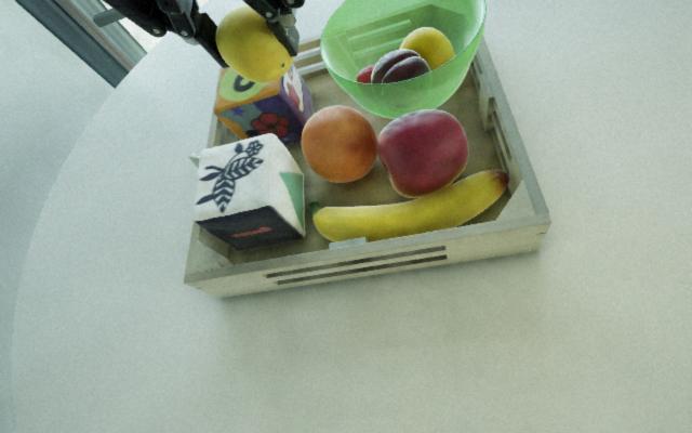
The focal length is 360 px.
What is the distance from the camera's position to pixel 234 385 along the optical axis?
314mm

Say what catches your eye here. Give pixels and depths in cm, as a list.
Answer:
- yellow lemon (250,34): 24.7 cm
- red apple (437,153): 28.3 cm
- toy cube (231,178): 31.1 cm
- orange fruit (327,142): 31.4 cm

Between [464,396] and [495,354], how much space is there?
3.9cm

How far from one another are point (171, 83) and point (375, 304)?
48.6 cm

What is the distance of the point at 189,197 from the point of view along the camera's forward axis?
0.43 metres

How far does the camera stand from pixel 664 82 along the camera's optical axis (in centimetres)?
32.2

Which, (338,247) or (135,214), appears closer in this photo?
(338,247)

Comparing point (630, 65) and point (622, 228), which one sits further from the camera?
point (630, 65)

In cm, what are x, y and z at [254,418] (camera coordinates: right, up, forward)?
(-7.6, -16.8, 29.6)

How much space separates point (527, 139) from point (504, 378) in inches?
8.45

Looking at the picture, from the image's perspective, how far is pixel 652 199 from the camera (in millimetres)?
282

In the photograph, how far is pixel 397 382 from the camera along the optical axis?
0.28 meters

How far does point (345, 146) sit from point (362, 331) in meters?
0.16

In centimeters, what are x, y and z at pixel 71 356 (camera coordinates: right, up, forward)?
(-29.4, -15.0, 38.0)

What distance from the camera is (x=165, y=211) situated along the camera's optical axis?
437mm

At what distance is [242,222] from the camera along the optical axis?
0.999 ft

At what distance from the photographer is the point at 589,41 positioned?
36.6 centimetres
